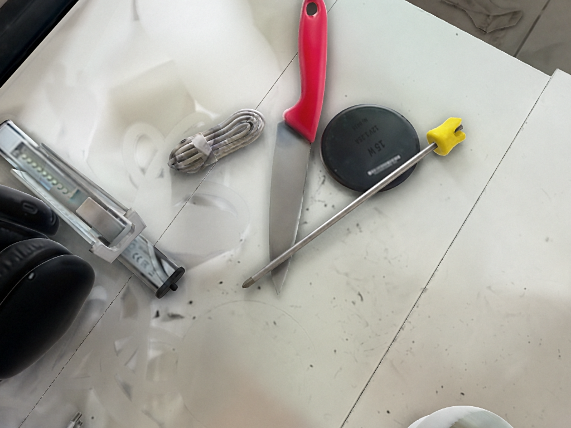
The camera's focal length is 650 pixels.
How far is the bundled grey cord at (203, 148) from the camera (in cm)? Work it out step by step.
Real size ≈ 9.5 cm
Edge pixels: (169, 167), (264, 117)
Apparent size = √((264 - 169)² + (167 - 117)²) = 107 px
Depth = focal length · real size / apparent size = 650 · 9.5 / 107 = 57.7 cm
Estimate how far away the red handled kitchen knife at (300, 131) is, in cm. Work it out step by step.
Real size ≈ 3.6 cm
Edge pixels: (277, 127), (315, 134)
Apparent size = √((315 - 277)² + (134 - 127)²) = 39 px
Depth = focal length · real size / apparent size = 650 · 3.6 / 39 = 60.0 cm
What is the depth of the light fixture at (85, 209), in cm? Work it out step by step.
Real size ≈ 3.8 cm
Edge pixels: (73, 228), (101, 188)
Apparent size = √((101 - 73)² + (228 - 188)²) = 49 px
Depth = focal length · real size / apparent size = 650 · 3.8 / 49 = 50.4 cm
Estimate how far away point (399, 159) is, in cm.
57.1
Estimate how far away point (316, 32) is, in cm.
60.4
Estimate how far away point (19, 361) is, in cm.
47.7
